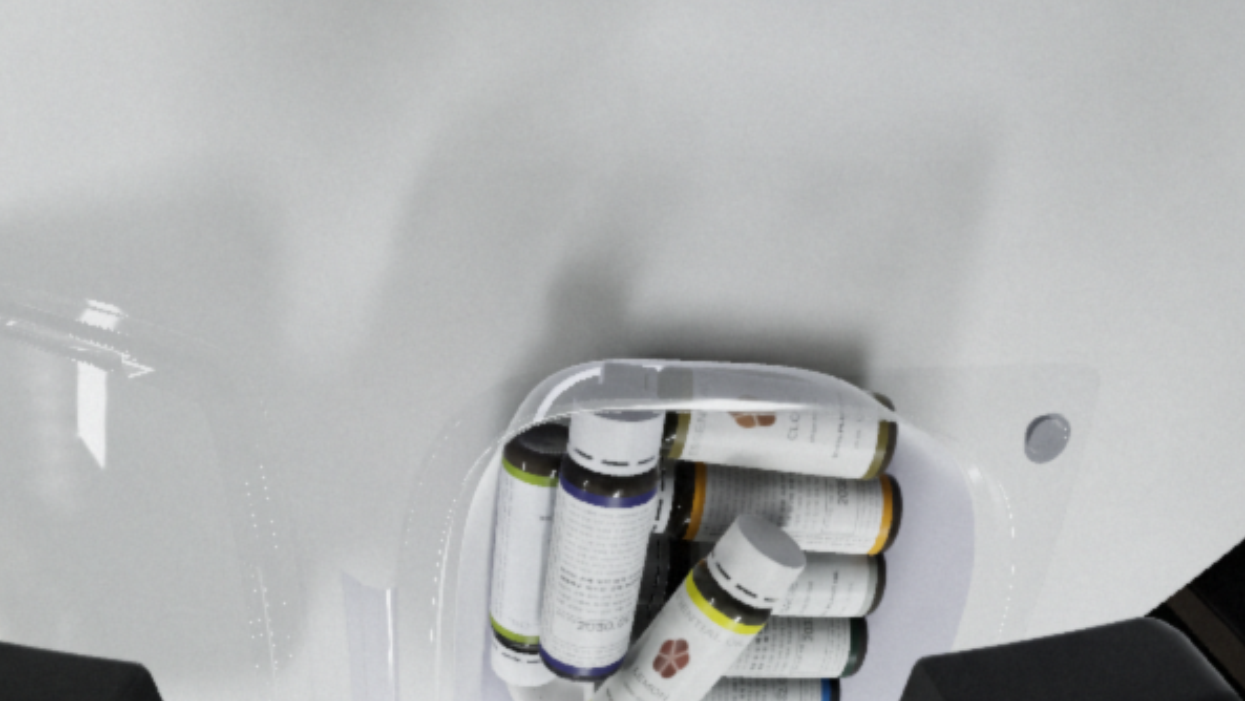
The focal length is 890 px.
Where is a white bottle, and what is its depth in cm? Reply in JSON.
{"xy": [614, 544], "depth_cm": 20.0}
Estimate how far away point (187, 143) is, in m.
0.223
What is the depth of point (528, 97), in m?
0.220
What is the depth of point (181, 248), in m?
0.231
